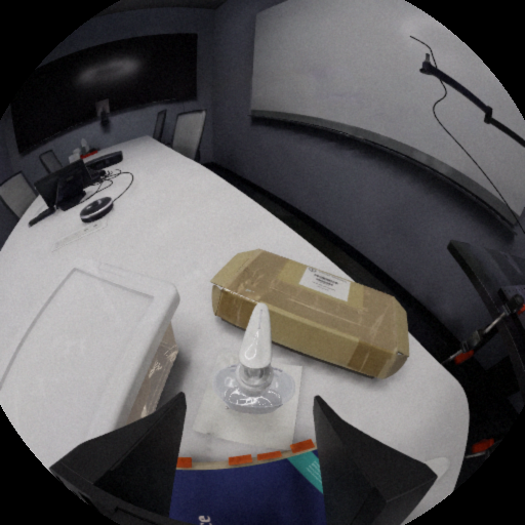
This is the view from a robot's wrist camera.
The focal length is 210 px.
1. Figure out the three-component gripper-frame offset to pixel x=191, y=449. Use cm.
left 7.8 cm / down 13.6 cm / forward 8.4 cm
2. Which sits nearest the claw tips: pixel x=399, y=378 or pixel x=310, y=346?
pixel x=310, y=346
3. If the gripper moves 29 cm in the direction it points, is it still short of the brown cardboard box seen at x=367, y=344, or not?
no
4. What side-to-side motion aligns the claw with the brown cardboard box seen at x=367, y=344, in cm?
right 13.7 cm
